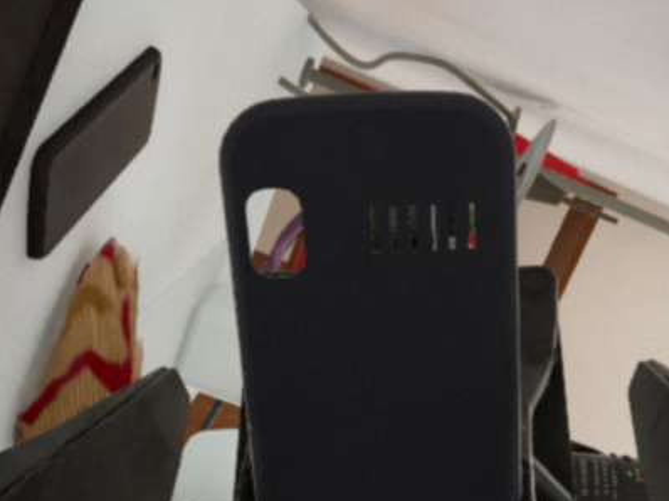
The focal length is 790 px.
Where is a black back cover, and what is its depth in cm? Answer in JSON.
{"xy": [394, 468], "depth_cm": 15.0}
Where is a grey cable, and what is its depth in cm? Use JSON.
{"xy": [389, 58], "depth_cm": 76.0}
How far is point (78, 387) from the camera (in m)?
0.36
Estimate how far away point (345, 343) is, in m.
0.14
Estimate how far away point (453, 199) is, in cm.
13.8
